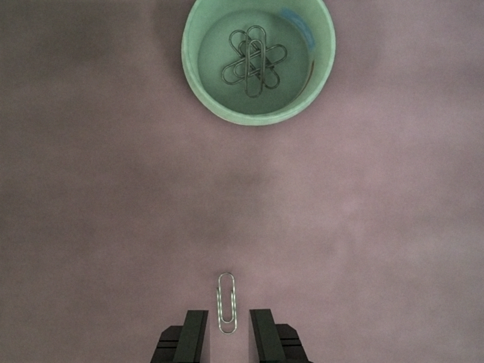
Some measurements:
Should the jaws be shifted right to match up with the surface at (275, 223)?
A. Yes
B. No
A
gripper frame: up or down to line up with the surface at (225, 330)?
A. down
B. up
A
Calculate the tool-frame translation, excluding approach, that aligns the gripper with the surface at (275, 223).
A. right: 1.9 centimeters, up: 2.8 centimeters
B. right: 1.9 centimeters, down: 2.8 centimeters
A
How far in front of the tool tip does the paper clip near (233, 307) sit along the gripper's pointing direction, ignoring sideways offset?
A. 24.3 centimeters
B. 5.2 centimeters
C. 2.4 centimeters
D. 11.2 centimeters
B
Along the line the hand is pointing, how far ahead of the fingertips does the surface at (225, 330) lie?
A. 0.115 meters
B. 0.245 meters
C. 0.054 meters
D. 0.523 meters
C
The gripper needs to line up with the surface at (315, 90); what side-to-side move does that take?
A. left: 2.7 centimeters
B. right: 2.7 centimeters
B
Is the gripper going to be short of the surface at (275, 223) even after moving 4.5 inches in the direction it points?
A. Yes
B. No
B
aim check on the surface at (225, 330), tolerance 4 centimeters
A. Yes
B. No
A
